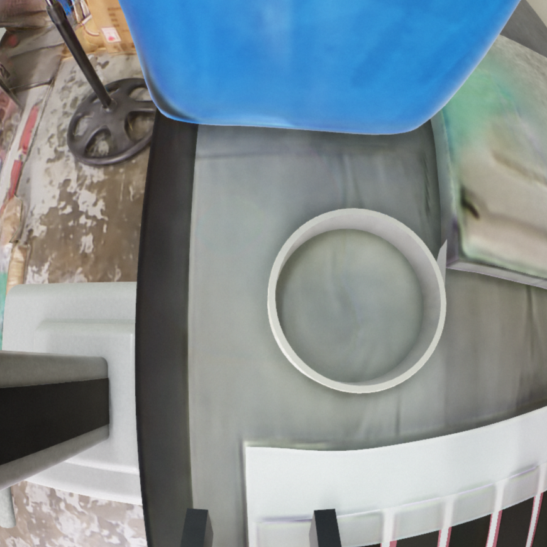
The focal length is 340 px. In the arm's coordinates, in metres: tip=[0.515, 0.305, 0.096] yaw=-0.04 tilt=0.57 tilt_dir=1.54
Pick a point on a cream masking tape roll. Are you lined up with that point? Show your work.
Cream masking tape roll: pixel (348, 219)
Going straight down, the gripper lands at: (262, 477)
Gap right in the image: about 0.042 m
Gap up in the image: about 0.122 m
Image right, in the arm's axes = (cos(yaw), sin(yaw)) = (cos(-0.04), sin(-0.04)) = (0.999, -0.040)
Image up, in the arm's axes = (-sin(yaw), cos(yaw)) = (0.040, 0.999)
Move = gap right * image right + gap up * image up = 0.042 * (0.999, -0.040) + 0.122 * (0.040, 0.999) = (0.047, 0.120) m
Target = tip + move = (0.515, 0.305) + (0.047, 0.120) = (0.562, 0.425) m
Length of the move = sqrt(0.047^2 + 0.120^2) = 0.129 m
Lined up (within 0.02 m)? 0.129 >= 0.02, so no
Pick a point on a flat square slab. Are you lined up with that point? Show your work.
Flat square slab: pixel (546, 188)
Going straight down, the gripper lands at: (262, 477)
Gap right in the image: about 0.178 m
Gap up in the image: about 0.150 m
Image right, in the arm's axes = (cos(yaw), sin(yaw)) = (cos(-0.04), sin(-0.04)) = (0.999, -0.040)
Image up, in the arm's axes = (-sin(yaw), cos(yaw)) = (0.040, 0.999)
Move = gap right * image right + gap up * image up = 0.178 * (0.999, -0.040) + 0.150 * (0.040, 0.999) = (0.184, 0.143) m
Target = tip + move = (0.515, 0.305) + (0.184, 0.143) = (0.699, 0.448) m
Length of the move = sqrt(0.184^2 + 0.143^2) = 0.233 m
Lined up (within 0.02 m)? 0.233 >= 0.02, so no
